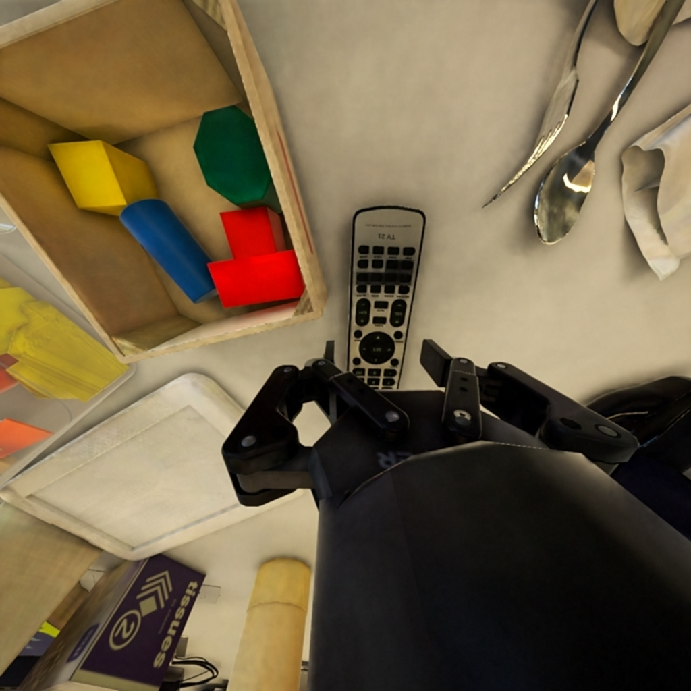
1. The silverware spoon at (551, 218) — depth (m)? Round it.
0.15 m
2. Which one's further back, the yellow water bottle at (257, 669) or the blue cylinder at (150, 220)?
the yellow water bottle
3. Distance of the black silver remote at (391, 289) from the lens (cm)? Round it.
15 cm
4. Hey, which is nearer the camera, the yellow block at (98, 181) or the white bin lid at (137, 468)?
the yellow block
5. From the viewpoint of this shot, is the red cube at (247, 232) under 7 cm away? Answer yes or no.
no
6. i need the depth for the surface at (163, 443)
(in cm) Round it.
23 cm
